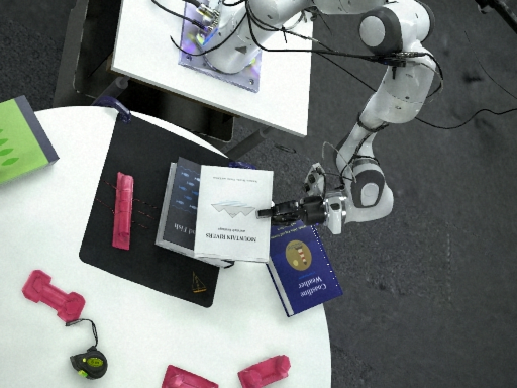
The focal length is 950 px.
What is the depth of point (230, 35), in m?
2.498
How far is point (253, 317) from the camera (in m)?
2.474
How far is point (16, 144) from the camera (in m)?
2.232
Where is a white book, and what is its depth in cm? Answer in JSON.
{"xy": [216, 211], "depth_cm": 235.6}
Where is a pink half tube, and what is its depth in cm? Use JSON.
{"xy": [127, 188], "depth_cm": 236.5}
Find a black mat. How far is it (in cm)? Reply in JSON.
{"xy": [128, 155], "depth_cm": 243.1}
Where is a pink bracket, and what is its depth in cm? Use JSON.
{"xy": [246, 376], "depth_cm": 237.3}
